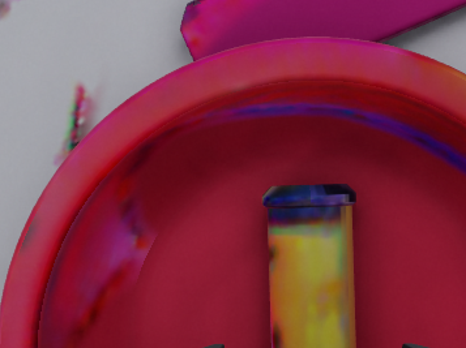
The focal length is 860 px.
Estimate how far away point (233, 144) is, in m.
0.284
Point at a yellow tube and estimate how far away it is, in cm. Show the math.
Position in the image: (299, 300)
Opposite edges: (270, 289), (353, 289)
Span in the image = 353 - 270 = 83 px
Actual span: about 2.6 cm
Distance from the camera = focal length * actual span / span in the image = 860 * 2.6 / 83 = 26.9 cm
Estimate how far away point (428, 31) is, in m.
0.296
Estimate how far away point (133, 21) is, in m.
0.298
